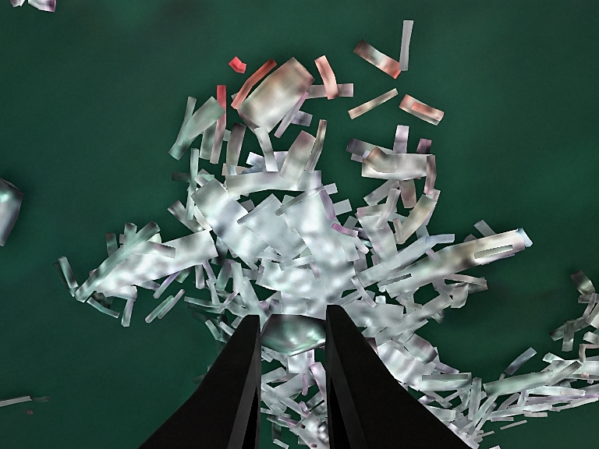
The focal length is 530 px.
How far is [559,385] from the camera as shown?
0.516ft

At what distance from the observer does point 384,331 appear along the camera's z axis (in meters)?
0.141

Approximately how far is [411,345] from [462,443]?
79 mm

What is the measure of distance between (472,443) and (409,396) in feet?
0.310

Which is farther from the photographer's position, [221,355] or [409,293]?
[409,293]

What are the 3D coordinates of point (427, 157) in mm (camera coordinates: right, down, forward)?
(27, -14, 115)

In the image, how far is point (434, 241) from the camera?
5.09 inches

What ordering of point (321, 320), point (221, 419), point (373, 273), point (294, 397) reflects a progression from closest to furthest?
point (221, 419) → point (321, 320) → point (373, 273) → point (294, 397)

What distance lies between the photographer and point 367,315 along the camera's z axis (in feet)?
0.452

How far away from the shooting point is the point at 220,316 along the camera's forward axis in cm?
14.5

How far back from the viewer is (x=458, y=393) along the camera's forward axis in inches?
5.89

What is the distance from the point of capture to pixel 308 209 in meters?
0.122

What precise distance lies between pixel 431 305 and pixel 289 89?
6.5 cm

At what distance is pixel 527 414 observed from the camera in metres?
0.150

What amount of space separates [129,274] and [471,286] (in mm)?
88

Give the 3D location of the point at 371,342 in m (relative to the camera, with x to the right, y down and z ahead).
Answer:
(0.018, 0.030, 0.138)

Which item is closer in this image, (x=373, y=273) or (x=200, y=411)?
(x=200, y=411)
